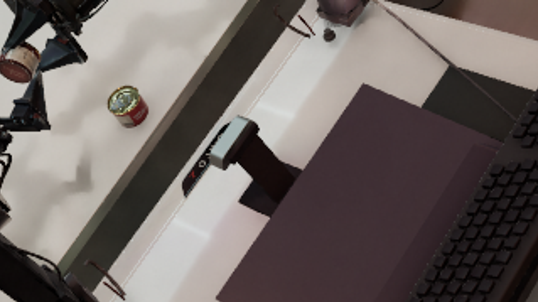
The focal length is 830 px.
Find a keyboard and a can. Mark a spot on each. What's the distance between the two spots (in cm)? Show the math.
Keyboard: at (484, 235), depth ≈ 91.7 cm
Can: at (16, 66), depth ≈ 117.1 cm
Gap across the image ≈ 62.5 cm
Depth gap = 117.1 − 91.7 = 25.4 cm
Distance = √(gap across the image² + depth gap²) = √(62.5² + 25.4²) = 67.5 cm
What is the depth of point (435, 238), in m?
1.002
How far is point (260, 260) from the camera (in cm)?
104.2
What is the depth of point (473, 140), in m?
1.048
